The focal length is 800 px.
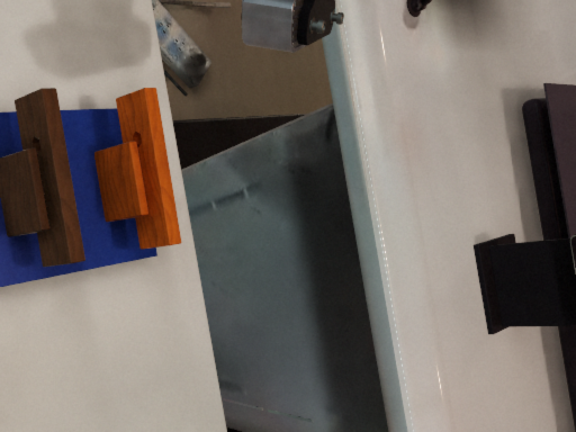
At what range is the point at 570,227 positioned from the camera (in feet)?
2.407

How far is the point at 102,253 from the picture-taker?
424 millimetres

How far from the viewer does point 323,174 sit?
0.827 meters

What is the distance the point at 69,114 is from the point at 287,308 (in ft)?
1.677

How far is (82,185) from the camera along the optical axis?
0.419 m

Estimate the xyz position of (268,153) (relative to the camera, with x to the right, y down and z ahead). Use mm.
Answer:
(-22, -69, 884)

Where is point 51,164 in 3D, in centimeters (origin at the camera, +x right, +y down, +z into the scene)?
(-10.7, -2.3, 36.1)

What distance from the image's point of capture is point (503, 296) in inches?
27.82

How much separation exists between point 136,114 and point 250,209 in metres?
0.508

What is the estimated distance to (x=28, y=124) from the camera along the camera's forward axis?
37.0cm

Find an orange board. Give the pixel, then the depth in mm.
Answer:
(135, 108), 407 mm

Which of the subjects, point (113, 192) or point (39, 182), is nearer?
point (39, 182)

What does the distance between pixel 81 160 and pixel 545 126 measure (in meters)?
0.507

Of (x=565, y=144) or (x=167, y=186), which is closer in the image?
(x=167, y=186)

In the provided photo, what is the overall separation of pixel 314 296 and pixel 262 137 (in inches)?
7.31

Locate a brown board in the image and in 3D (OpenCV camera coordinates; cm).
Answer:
(47, 119), at (-10.8, -4.3, 36.0)

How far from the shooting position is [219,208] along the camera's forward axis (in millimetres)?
948

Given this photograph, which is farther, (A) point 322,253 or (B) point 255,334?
(B) point 255,334

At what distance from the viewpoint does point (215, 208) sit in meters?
0.954
